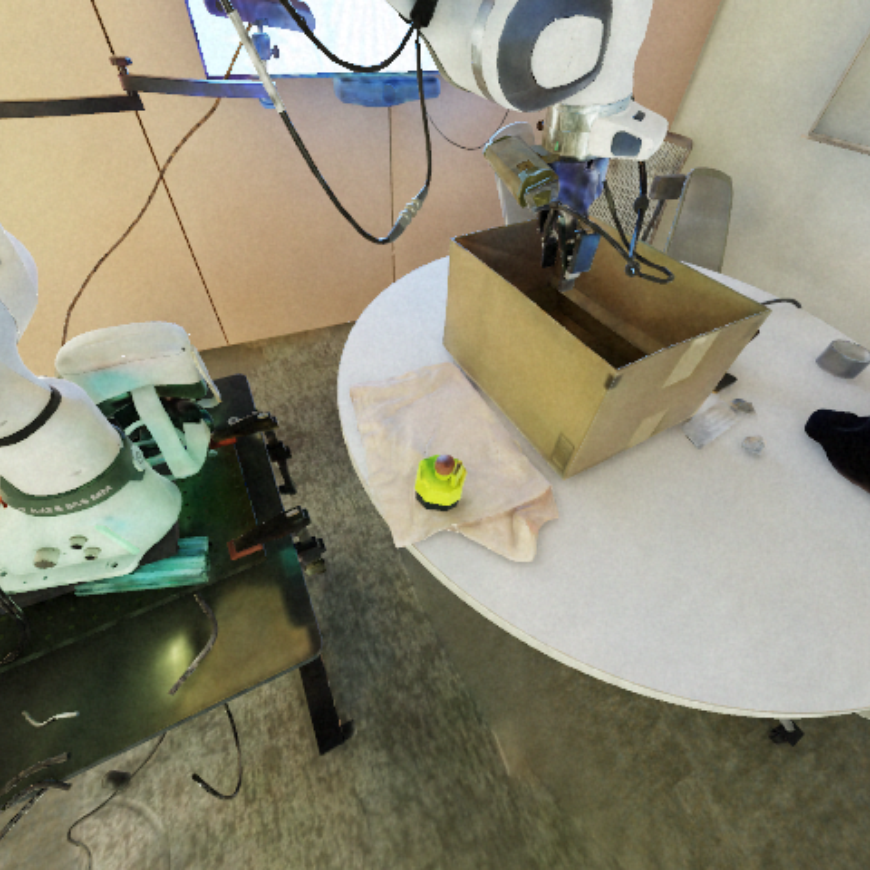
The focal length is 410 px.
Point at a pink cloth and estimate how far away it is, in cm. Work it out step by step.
Position in the image: (403, 426)
Edge pixels: (369, 489), (521, 453)
Apparent size = √((521 - 369)² + (489 - 453)²) = 156 px
Real size ≈ 28.7 cm
Depth = focal length · real size / apparent size = 410 · 28.7 / 156 = 75.4 cm
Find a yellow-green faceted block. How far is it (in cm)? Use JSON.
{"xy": [437, 484], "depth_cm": 65.5}
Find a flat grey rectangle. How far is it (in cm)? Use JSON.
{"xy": [727, 417], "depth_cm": 89.2}
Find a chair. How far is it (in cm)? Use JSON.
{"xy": [689, 245], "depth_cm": 152.9}
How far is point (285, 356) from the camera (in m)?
2.073
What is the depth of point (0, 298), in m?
0.359
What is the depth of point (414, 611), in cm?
128.2
